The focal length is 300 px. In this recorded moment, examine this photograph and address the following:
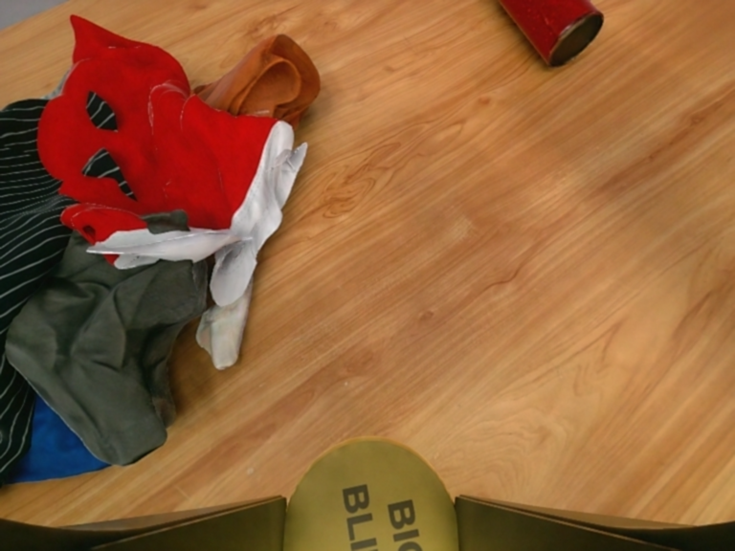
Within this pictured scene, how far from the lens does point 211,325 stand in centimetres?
18.5

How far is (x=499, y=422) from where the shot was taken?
0.172 m

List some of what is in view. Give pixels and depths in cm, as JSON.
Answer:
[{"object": "dark grey cloth", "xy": [100, 378], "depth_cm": 13.8}, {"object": "red garment", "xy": [185, 143], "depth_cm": 18.7}]

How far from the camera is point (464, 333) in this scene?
0.188 meters

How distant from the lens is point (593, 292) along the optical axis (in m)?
0.194

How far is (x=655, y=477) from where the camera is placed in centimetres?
16.2

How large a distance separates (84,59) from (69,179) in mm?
88

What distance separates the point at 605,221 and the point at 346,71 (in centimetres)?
23.1

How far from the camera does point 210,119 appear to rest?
17.6 cm

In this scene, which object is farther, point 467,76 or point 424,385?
point 467,76

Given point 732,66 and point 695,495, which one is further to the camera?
point 732,66

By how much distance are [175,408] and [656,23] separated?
0.479m

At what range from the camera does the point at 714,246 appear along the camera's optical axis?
0.201 meters

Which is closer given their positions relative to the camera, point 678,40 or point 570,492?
point 570,492

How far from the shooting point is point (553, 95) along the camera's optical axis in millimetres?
243

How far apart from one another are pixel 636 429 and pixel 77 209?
0.318 meters

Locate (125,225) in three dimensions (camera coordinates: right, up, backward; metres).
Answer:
(-0.122, 0.025, -0.153)

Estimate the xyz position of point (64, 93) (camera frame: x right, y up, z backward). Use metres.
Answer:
(-0.199, 0.119, -0.199)
